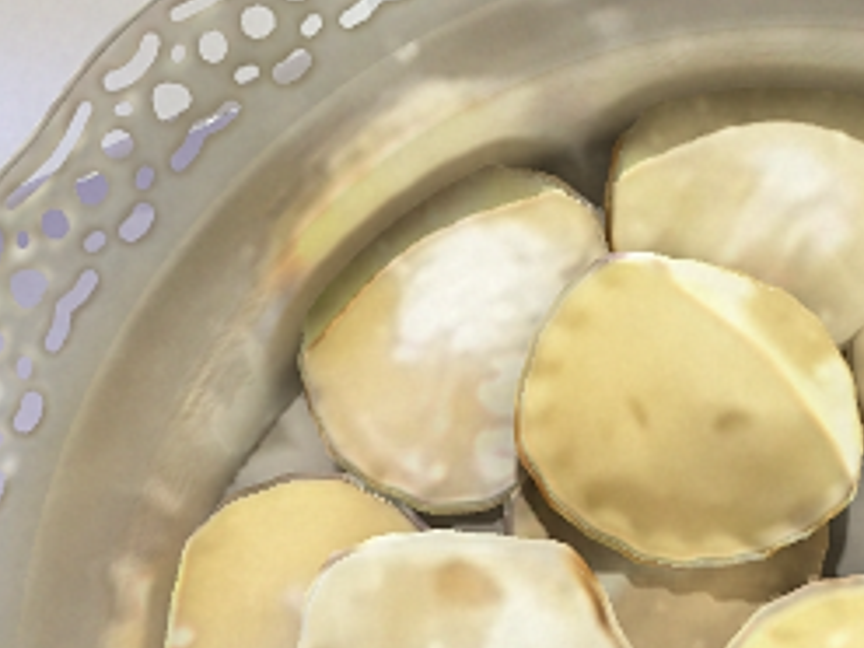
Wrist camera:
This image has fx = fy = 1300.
### What would you say the width of the yellow pastry seen at column 652, row 446 is, in m? Tell me briefly.
About 0.05 m, judging by the image.

### camera to the yellow pastry seen at column 652, row 446 distance pls
In m, please. Tell me briefly.
0.20 m from the camera.

### Quick one: depth of the floury yellow pastry seen at column 400, row 418, in m? Tell me briefly.
It's about 0.21 m away.

